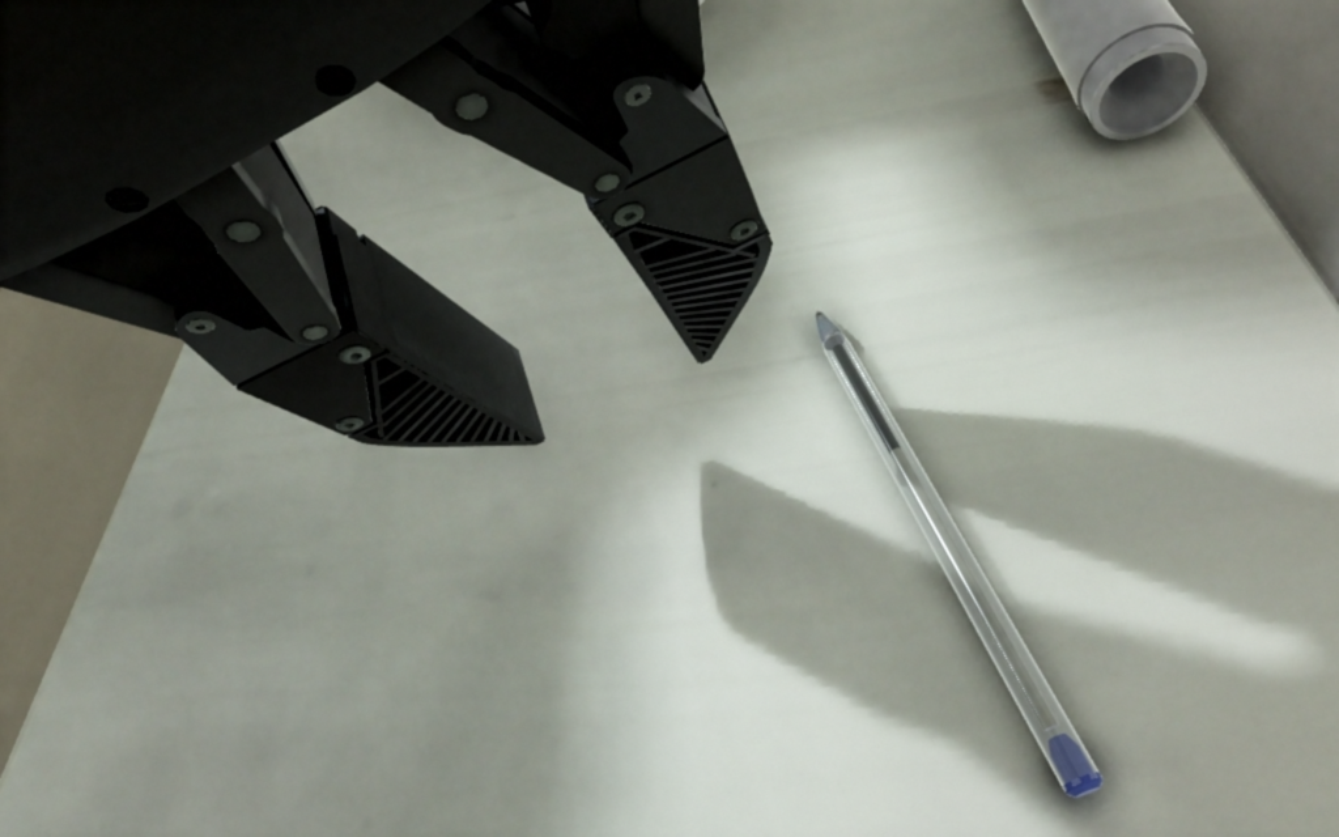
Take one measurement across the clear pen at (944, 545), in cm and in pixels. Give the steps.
True size ≈ 13.4 cm
Opposite edges: (815, 323), (1088, 793)
Apparent size = √((1088 - 815)² + (793 - 323)²) = 544 px
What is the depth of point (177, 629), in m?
0.234
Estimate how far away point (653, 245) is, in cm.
14.1
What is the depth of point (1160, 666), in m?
0.174
